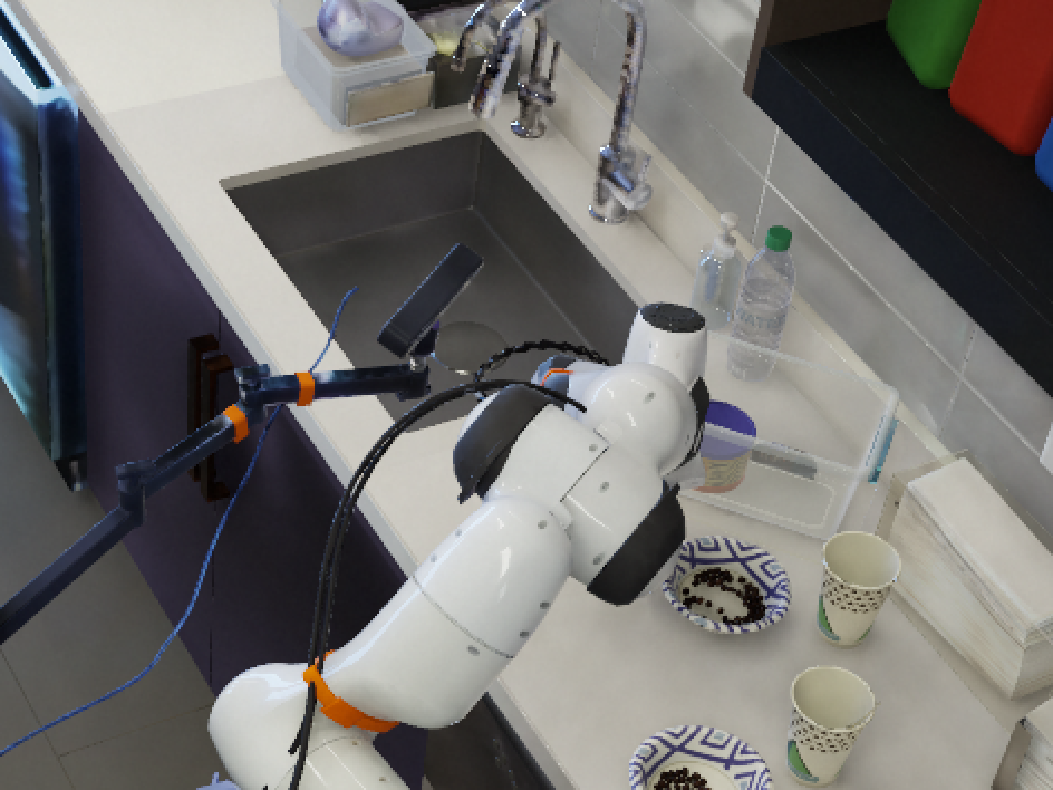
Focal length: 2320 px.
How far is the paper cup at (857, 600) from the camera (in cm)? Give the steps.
Physical size ≈ 13.0 cm
Opposite edges: (854, 646), (863, 532)
Apparent size = √((863 − 854)² + (646 − 532)²) = 114 px
Depth = focal length × physical size / apparent size = 2320 × 13.0 / 114 = 264.6 cm
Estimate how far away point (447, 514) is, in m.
2.683
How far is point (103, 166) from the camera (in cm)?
330.1
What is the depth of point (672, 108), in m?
3.022
